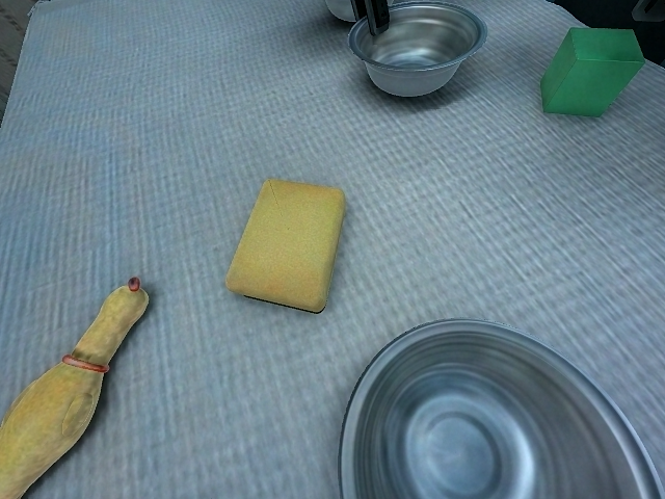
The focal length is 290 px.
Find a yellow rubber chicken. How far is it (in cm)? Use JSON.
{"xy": [46, 402], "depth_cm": 16.4}
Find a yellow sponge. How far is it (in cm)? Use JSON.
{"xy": [275, 262], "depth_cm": 19.8}
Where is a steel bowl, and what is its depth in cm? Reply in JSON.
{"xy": [414, 26], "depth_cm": 32.3}
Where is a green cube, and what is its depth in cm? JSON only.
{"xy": [594, 83], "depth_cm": 25.4}
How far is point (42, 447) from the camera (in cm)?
15.9
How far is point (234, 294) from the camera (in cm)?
22.1
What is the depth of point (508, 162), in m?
0.260
